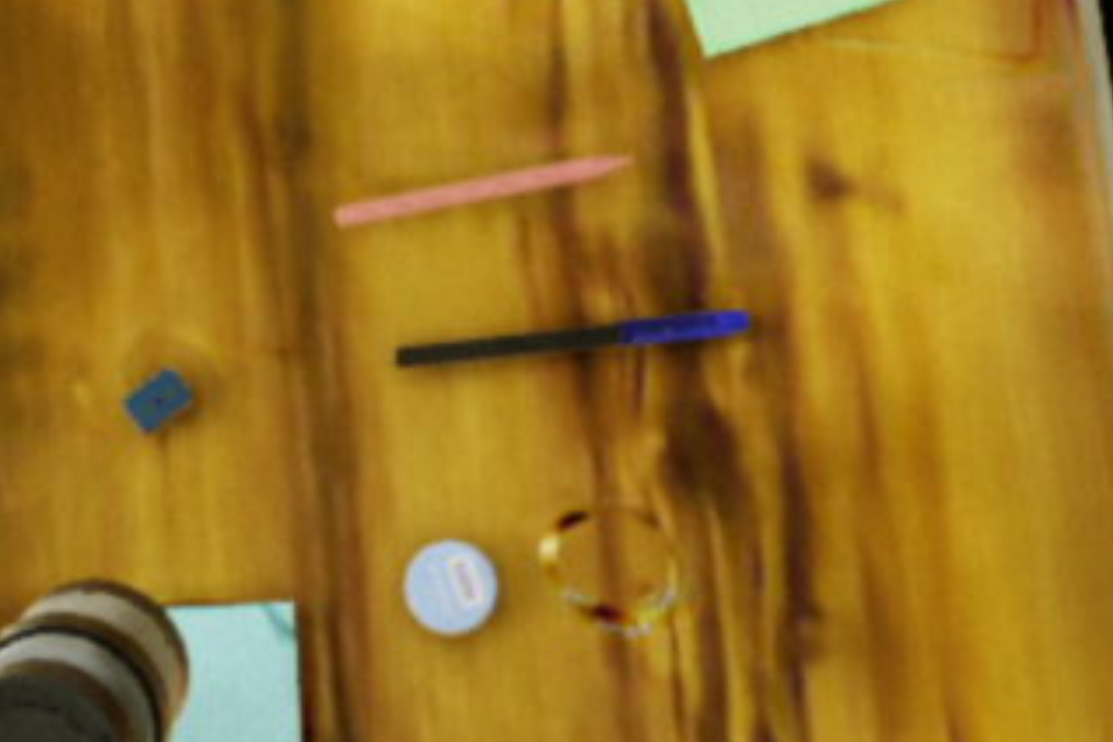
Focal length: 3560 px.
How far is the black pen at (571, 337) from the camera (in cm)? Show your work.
Real size ~ 15.2 cm
Endpoints: (395, 356), (748, 320)
Apparent size = sqrt((748 - 395)**2 + (356 - 320)**2) = 355 px
Distance from the camera = focal length * real size / apparent size = 3560 * 15.2 / 355 = 152.4 cm
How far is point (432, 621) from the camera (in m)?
1.49
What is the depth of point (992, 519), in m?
1.51
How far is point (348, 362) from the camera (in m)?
1.55
